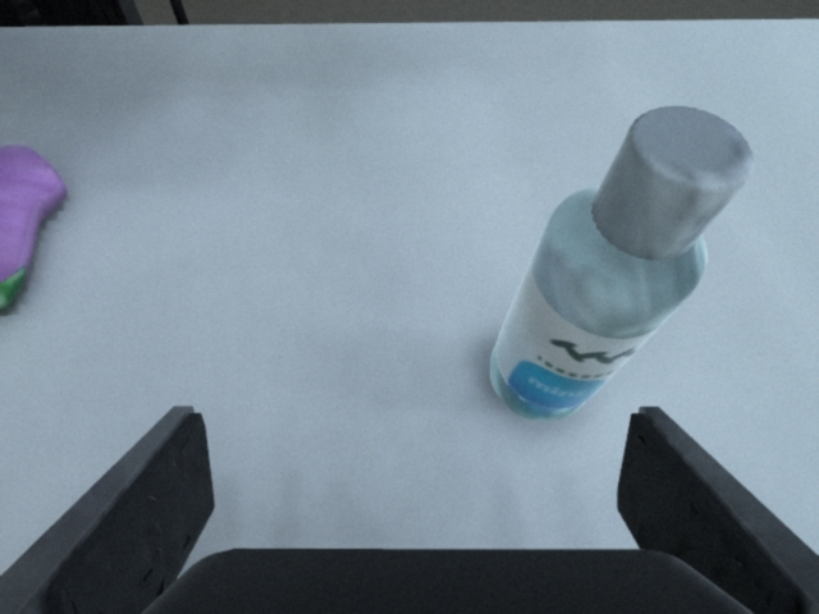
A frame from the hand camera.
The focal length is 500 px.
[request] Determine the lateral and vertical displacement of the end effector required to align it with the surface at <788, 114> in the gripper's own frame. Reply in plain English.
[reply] I'd say 22.3 cm to the right and 8.1 cm up.
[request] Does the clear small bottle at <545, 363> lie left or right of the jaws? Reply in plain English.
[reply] Right, that's it.
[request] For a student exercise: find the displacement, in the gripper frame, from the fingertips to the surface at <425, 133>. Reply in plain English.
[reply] It's 0.7 cm to the right, 6.9 cm up and 19.9 cm forward.
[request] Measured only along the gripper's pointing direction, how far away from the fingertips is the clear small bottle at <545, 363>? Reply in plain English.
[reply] That'd be 5.0 cm.
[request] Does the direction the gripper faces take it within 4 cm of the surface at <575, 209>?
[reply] No.
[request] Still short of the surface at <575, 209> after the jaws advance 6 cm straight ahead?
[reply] No.
